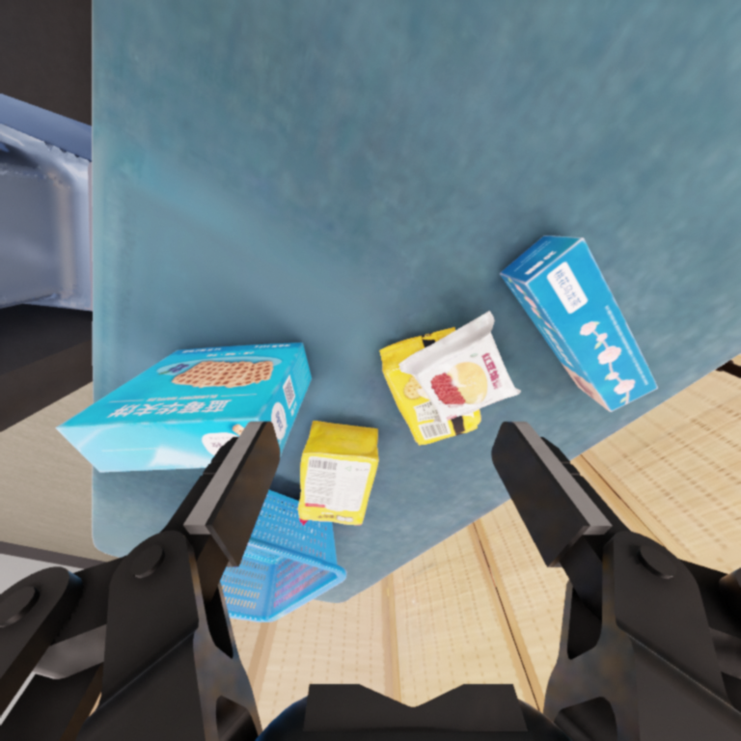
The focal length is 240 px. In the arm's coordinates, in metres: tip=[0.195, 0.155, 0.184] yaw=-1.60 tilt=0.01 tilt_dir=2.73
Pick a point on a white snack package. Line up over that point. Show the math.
White snack package: pixel (479, 374)
Going straight down, the gripper lands at: (376, 299)
Gap right in the picture: about 0.099 m
Gap up in the picture: about -0.053 m
Picture right, in the arm's axes = (cos(yaw), sin(yaw)) = (cos(-1.60), sin(-1.60)) = (-0.029, -1.000)
Picture up, in the arm's axes = (-sin(yaw), cos(yaw)) = (1.000, -0.029)
Move = gap right * picture right + gap up * picture up = 0.099 * (-0.029, -1.000) + (-0.053) * (1.000, -0.029) = (-0.056, -0.097) m
Target = tip + move = (0.195, 0.155) + (-0.056, -0.097) = (0.139, 0.058) m
Length of the move = sqrt((-0.056)^2 + (-0.097)^2) = 0.112 m
Lined up already (within 0.02 m)? 0.112 >= 0.02, so no
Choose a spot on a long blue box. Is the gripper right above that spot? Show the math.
Long blue box: pixel (550, 290)
Going straight down, the gripper lands at: (376, 299)
Gap right in the picture: about 0.152 m
Gap up in the picture: about 0.021 m
Picture right, in the arm's axes = (cos(yaw), sin(yaw)) = (cos(-1.60), sin(-1.60)) = (-0.029, -1.000)
Picture up, in the arm's axes = (-sin(yaw), cos(yaw)) = (1.000, -0.029)
Move = gap right * picture right + gap up * picture up = 0.152 * (-0.029, -1.000) + 0.021 * (1.000, -0.029) = (0.017, -0.153) m
Target = tip + move = (0.195, 0.155) + (0.017, -0.153) = (0.212, 0.002) m
Length of the move = sqrt(0.017^2 + (-0.153)^2) = 0.154 m
Lined up (within 0.02 m)? 0.154 >= 0.02, so no
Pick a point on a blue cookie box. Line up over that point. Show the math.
Blue cookie box: pixel (220, 388)
Going straight down, the gripper lands at: (376, 299)
Gap right in the picture: about -0.143 m
Gap up in the picture: about -0.057 m
Picture right, in the arm's axes = (cos(yaw), sin(yaw)) = (cos(-1.60), sin(-1.60)) = (-0.029, -1.000)
Picture up, in the arm's axes = (-sin(yaw), cos(yaw)) = (1.000, -0.029)
Move = gap right * picture right + gap up * picture up = -0.143 * (-0.029, -1.000) + (-0.057) * (1.000, -0.029) = (-0.053, 0.145) m
Target = tip + move = (0.195, 0.155) + (-0.053, 0.145) = (0.142, 0.300) m
Length of the move = sqrt((-0.053)^2 + 0.145^2) = 0.154 m
Lined up already (within 0.02 m)? 0.154 >= 0.02, so no
